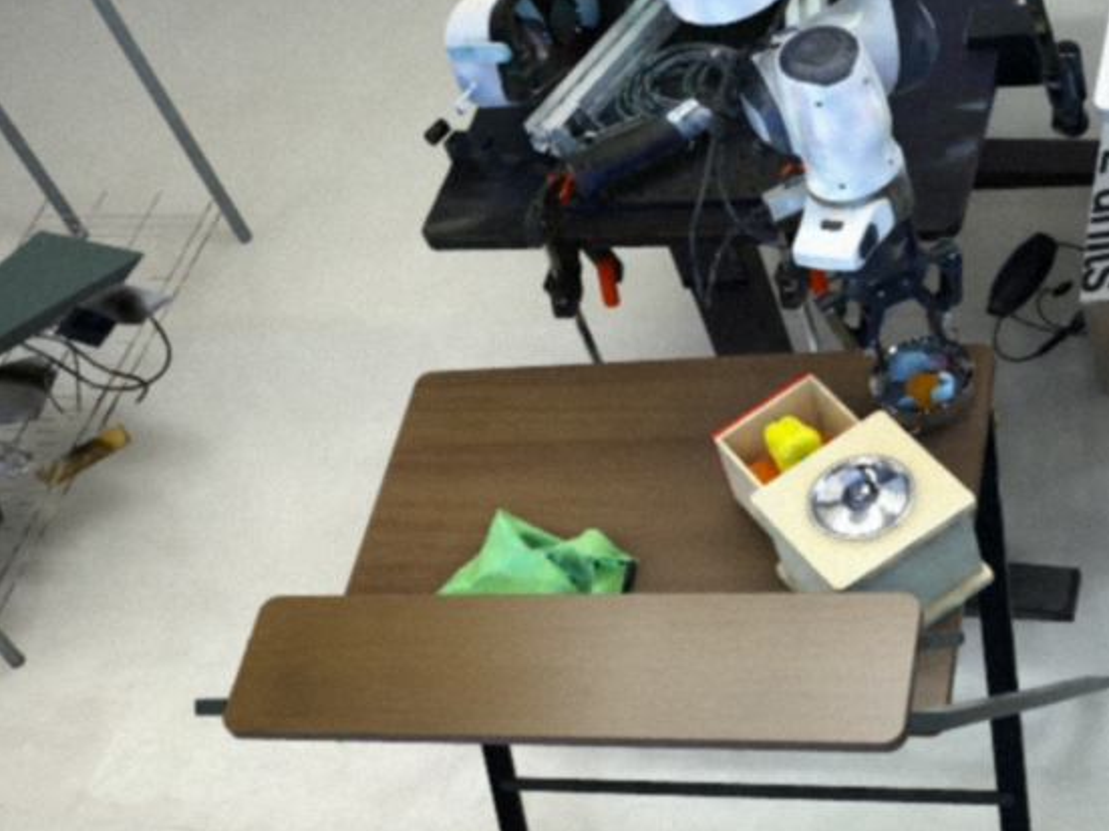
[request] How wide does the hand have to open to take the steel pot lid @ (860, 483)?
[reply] Approximately 0.10 meters
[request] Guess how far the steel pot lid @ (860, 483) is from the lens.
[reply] Approximately 1.87 meters
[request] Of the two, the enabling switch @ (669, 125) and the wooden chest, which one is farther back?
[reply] The enabling switch
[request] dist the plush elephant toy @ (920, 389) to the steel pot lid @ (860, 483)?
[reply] Approximately 0.21 meters
